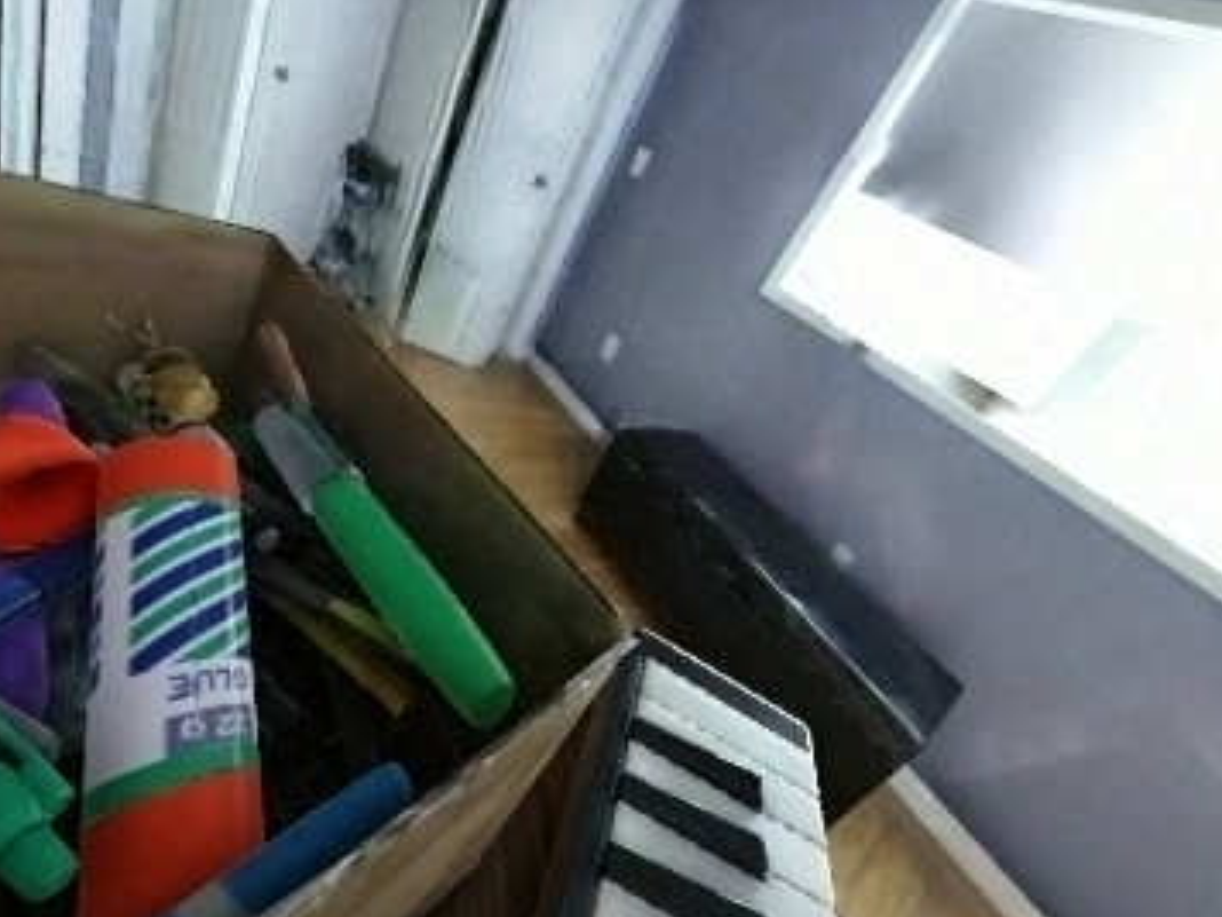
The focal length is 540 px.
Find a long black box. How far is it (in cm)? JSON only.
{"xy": [653, 516], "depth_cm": 174.3}
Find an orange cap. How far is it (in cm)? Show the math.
Pixel: (49, 496)
Endpoints: (12, 415), (12, 549)
Apparent span = 549 − 415 = 134 px
True span ≈ 3.2 cm
Distance = focal length × true span ÷ apparent span = 540 × 3.2 ÷ 134 = 12.9 cm
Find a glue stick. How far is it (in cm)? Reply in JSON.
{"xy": [204, 791], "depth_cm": 10.0}
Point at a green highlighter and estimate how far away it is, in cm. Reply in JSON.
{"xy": [362, 527], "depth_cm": 15.0}
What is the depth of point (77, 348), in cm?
20.5
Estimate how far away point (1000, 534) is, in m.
1.509
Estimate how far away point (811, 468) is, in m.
1.883
